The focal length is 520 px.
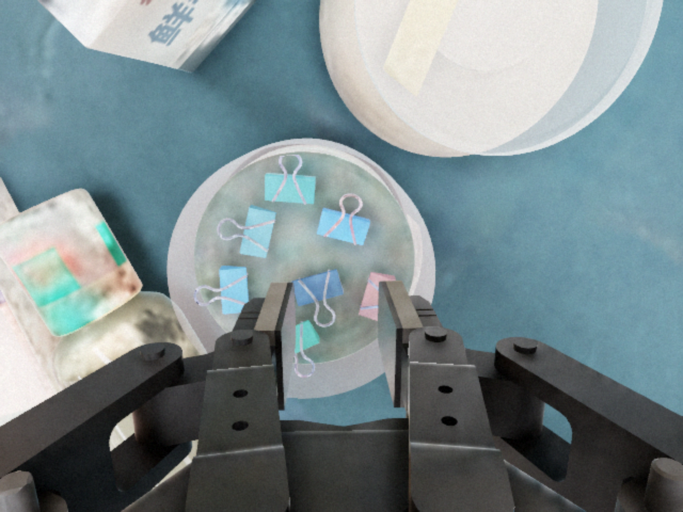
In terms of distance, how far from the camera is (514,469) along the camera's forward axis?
3.10 inches

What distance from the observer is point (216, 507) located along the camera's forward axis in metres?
0.060

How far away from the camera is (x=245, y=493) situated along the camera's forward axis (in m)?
0.062

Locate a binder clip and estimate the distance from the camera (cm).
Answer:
(339, 229), 20.3 cm

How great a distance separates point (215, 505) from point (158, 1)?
13.8 centimetres

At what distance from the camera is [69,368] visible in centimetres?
21.2

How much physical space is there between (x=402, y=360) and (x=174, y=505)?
6.7cm

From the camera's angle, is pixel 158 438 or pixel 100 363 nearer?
pixel 158 438

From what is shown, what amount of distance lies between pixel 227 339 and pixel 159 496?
0.154ft

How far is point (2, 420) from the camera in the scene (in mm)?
241

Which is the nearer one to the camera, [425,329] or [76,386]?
[76,386]

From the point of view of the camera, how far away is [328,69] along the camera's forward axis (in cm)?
23.2

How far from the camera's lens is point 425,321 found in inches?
5.45

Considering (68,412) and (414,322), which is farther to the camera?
(414,322)

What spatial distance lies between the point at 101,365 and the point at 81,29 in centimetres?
13.2

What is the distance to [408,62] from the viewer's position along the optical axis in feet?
0.588

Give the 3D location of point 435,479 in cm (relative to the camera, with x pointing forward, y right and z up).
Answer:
(6.4, 1.2, -2.8)

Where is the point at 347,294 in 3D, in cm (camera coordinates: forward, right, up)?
(21.6, 0.2, -1.6)
